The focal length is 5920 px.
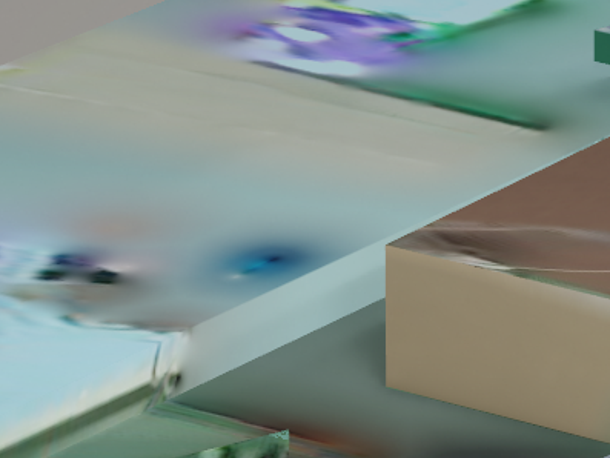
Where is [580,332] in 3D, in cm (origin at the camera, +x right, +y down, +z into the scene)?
(18.6, 7.0, 400.6)

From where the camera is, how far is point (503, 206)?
4.15 metres

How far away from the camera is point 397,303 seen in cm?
409.4

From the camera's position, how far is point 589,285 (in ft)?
13.15

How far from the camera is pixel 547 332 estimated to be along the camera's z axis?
402.2 centimetres

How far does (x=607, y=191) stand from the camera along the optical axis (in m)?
4.18

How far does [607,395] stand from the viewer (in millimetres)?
4007

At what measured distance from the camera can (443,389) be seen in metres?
4.09

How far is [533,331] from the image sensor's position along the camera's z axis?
402.9cm

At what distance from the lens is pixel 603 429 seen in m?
4.02
